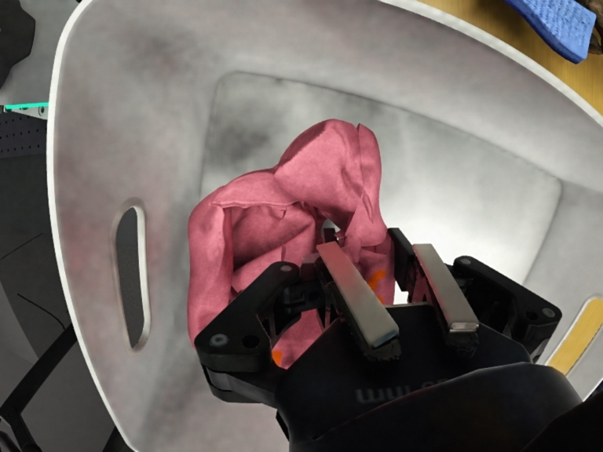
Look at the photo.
The spot at (83, 96) vs the spot at (323, 321): is the first one nearer the camera?
yep
Under 20 centimeters from the camera, the spot at (20, 173)?
nope
the depth at the spot at (410, 183)? (in cm)
~22.7 centimeters
Along the viewing direction, how far away is the spot at (156, 358)? (in cm)
~18.9 centimeters
Report the depth value at the spot at (364, 242). (in cm)
~14.5 centimeters
Compute the norm of the vector from the spot at (323, 321) to the spot at (364, 242). (in cm)
~4.8 centimeters
What depth would a depth sensor at the camera report for the spot at (204, 293)? (in cm)
~16.3 centimeters
